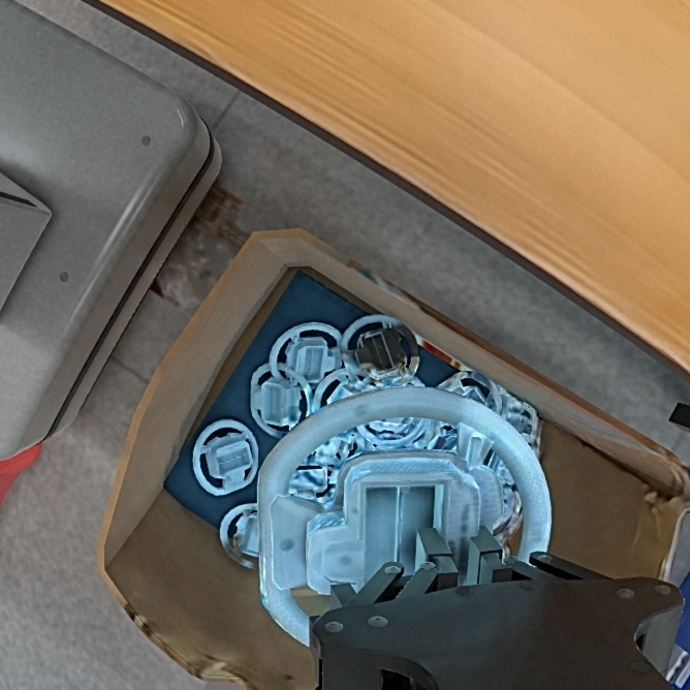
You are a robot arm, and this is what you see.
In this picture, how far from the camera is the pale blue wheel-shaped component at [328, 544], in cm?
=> Approximately 17.8 centimeters.
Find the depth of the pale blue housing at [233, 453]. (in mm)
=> Maybe 795 millimeters.
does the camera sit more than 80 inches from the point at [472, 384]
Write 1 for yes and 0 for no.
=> 0
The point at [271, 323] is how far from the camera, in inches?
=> 31.8 inches.
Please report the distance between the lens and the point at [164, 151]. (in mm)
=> It's 621 millimeters away.
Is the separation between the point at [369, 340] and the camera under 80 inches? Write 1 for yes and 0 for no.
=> 1
